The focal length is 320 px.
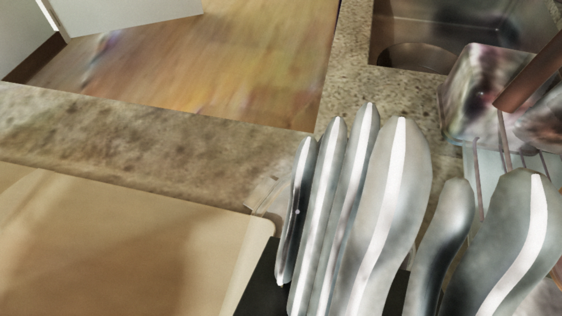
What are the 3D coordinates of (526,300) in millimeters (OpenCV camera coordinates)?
(208, 121, 272)

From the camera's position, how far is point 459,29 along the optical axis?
1.007m

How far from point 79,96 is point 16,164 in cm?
15.6

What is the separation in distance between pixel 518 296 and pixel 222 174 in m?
0.394

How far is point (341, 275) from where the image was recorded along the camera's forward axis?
0.356 ft

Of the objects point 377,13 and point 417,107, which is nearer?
point 417,107

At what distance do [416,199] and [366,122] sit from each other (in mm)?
43

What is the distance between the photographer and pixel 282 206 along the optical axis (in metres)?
0.422

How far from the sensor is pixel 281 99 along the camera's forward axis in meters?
1.787

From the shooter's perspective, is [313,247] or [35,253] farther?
[35,253]

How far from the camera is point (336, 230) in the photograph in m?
0.125

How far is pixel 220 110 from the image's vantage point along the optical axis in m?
1.731

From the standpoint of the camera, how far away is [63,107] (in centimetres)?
53.3

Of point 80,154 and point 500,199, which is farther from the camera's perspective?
point 80,154

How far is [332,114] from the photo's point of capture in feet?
1.728

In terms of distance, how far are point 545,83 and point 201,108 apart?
1538mm

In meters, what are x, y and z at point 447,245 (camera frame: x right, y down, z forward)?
(0.061, 0.032, 0.117)
